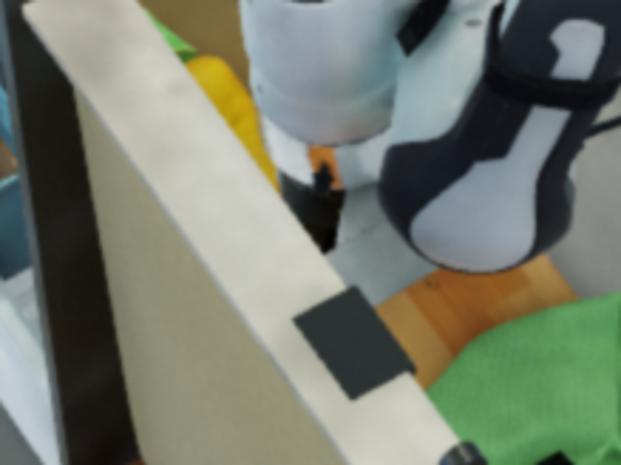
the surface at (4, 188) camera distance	2.79 m
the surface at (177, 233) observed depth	2.50 m
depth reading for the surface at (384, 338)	2.36 m
